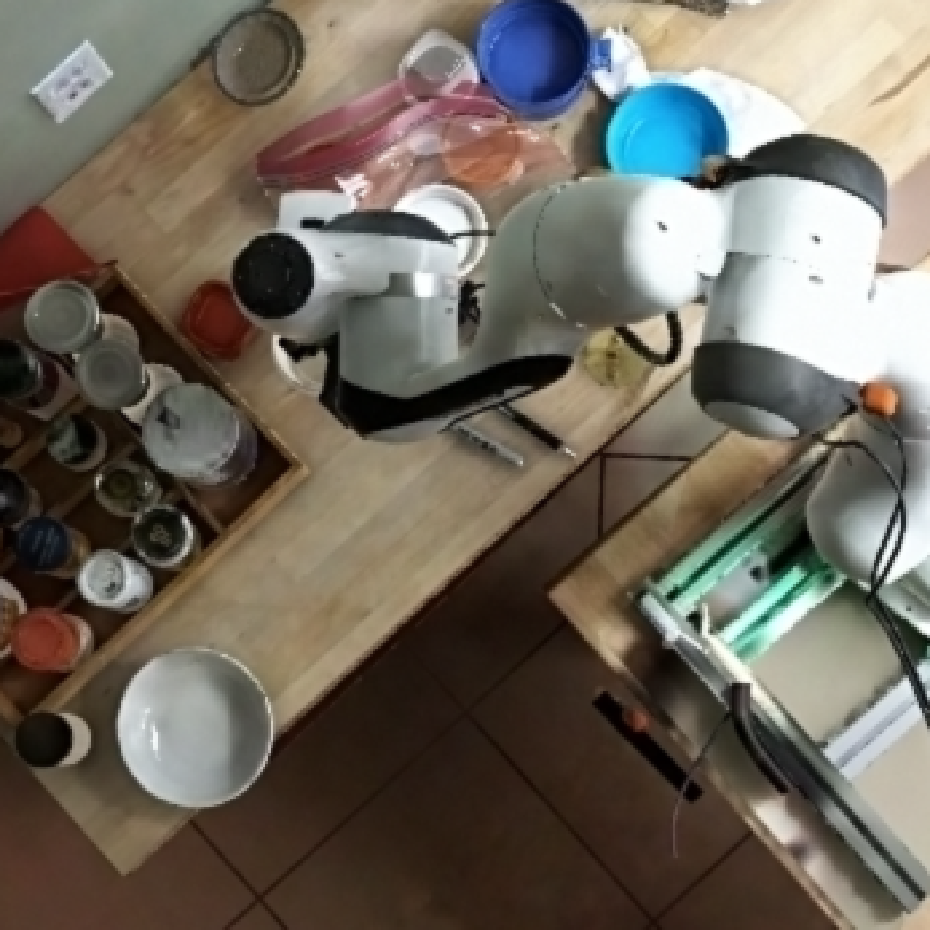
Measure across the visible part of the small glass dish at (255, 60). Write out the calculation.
Actual span ≈ 9.8 cm
Edges: (222, 93), (294, 21)
Apparent span = √((294 - 222)² + (93 - 21)²) = 102 px
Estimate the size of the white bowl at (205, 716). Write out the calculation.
Actual span ≈ 14.9 cm
Edges: (137, 670), (251, 785)
Apparent span = √((251 - 137)² + (785 - 670)²) = 162 px
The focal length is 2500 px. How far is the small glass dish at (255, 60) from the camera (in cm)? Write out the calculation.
Depth = focal length · actual span / apparent span = 2500 · 9.8 / 102 = 240.2 cm
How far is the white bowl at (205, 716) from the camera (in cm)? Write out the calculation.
Depth = focal length · actual span / apparent span = 2500 · 14.9 / 162 = 229.9 cm
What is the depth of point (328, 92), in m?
2.405
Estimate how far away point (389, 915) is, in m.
3.209
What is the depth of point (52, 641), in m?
2.232
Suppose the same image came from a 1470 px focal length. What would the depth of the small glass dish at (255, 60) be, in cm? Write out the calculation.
Depth = focal length · actual span / apparent span = 1470 · 9.8 / 102 = 141.2 cm
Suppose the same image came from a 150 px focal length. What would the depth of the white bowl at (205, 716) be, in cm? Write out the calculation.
Depth = focal length · actual span / apparent span = 150 · 14.9 / 162 = 13.8 cm
